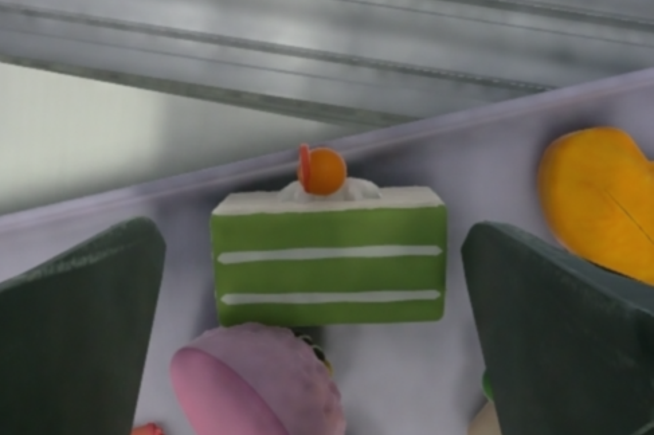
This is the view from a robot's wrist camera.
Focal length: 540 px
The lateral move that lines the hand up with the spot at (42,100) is 3.4 in to the left.
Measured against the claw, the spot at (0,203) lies left.
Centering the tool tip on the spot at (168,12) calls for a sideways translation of 2.1 in to the left.
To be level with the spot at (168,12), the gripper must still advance 4.2 in.
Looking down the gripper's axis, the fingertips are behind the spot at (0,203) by 1.0 in.
